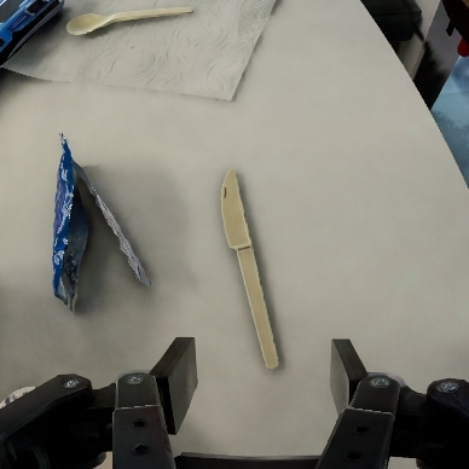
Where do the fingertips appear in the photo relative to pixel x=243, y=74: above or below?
Below

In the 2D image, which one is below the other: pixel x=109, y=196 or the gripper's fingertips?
The gripper's fingertips

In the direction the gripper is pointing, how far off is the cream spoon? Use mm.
228

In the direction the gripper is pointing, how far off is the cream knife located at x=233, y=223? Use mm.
127

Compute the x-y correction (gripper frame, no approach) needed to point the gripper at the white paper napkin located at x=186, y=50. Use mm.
80 left / 210 up

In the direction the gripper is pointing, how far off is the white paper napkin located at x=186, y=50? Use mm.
206

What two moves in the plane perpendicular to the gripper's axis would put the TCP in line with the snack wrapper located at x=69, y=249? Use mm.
153 left / 27 up

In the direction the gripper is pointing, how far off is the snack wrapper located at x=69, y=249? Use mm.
120

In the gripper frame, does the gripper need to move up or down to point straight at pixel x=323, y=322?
down

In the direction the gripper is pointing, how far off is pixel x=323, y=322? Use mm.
101

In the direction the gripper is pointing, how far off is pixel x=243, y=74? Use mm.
191

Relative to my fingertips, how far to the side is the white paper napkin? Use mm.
80 left

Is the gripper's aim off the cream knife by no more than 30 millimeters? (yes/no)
No

